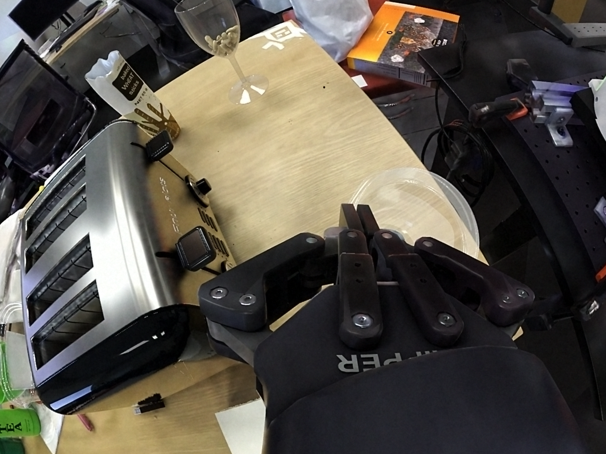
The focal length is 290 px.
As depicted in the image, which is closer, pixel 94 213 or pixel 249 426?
pixel 94 213

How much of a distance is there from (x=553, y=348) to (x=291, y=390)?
1.270 meters

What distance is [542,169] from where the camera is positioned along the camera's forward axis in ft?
0.924

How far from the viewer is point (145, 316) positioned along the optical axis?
17.4 centimetres

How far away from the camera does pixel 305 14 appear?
64.4cm

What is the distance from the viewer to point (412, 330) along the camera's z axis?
7.9 centimetres

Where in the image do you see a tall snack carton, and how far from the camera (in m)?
(146, 113), 0.416 m

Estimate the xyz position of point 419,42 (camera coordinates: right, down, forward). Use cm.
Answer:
(31.0, -49.1, 63.7)

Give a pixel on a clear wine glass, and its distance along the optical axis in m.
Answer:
(199, 16), 0.306 m

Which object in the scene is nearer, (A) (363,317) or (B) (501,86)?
(A) (363,317)

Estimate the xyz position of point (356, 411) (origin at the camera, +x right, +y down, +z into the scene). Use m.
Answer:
(0.008, 0.028, 0.038)

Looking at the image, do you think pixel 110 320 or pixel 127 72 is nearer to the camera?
pixel 110 320

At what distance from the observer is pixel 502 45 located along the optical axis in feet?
1.209

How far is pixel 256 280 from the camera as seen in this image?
96 millimetres

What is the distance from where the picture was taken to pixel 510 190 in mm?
1029

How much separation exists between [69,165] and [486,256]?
0.953 metres

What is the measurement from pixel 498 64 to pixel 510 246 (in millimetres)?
434

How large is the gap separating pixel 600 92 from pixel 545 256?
95.8 cm

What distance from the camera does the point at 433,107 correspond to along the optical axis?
2.510ft
